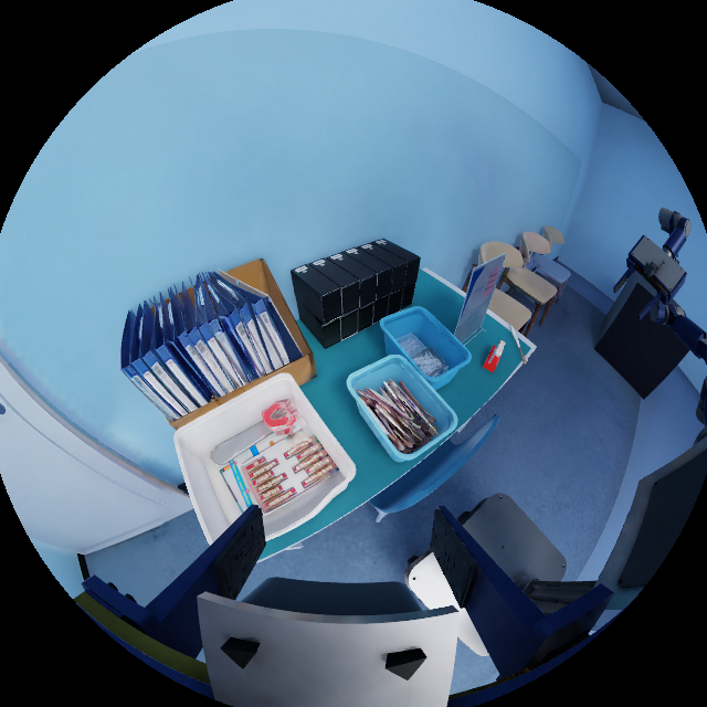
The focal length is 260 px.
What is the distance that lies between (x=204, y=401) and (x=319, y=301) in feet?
1.257

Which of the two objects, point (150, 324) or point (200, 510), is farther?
point (150, 324)

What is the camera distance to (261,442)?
57.2cm

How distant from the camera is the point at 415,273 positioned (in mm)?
819

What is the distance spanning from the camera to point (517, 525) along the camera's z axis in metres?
0.693

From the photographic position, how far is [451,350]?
67.0 centimetres

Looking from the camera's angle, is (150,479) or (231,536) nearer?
(231,536)

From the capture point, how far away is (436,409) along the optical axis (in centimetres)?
53.7

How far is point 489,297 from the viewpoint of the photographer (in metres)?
0.734

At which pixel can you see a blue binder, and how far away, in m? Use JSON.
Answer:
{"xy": [225, 287], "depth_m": 0.489}

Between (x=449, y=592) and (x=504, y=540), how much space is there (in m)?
0.282

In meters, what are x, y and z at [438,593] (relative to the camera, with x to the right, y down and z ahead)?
(0.286, 0.812, 0.565)

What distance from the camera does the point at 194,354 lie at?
444 mm

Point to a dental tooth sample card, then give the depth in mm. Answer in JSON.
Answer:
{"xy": [313, 464], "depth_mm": 537}

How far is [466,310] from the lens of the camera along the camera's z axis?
0.653 m

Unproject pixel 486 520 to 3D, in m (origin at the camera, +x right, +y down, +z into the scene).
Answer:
(0.497, 0.624, 0.728)

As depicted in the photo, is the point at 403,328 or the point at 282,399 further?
the point at 403,328

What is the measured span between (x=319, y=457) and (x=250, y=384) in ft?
0.776

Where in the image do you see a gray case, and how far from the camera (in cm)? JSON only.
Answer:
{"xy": [231, 444], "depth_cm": 55.9}

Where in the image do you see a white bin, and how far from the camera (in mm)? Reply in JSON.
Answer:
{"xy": [212, 494], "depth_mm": 465}

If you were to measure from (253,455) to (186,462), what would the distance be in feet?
0.539
